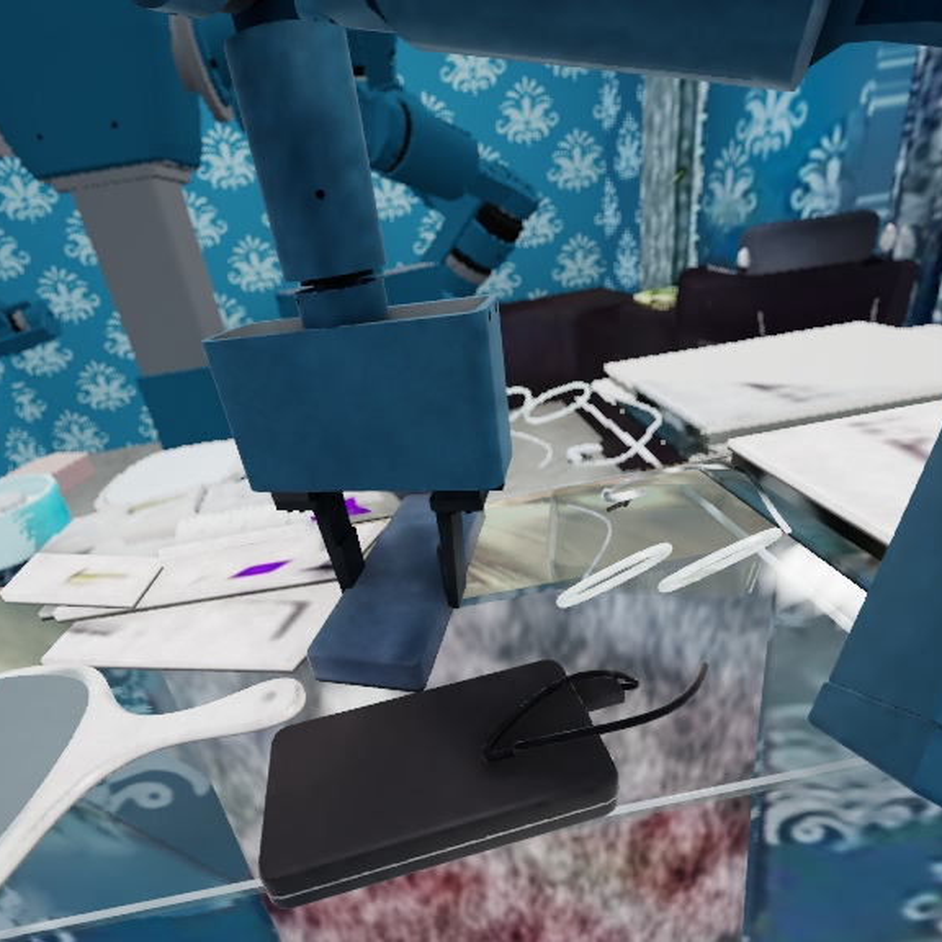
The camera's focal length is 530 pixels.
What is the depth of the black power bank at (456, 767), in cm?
20.1
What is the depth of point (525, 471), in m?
0.430
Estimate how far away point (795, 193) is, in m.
0.364
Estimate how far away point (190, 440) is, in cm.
39.0
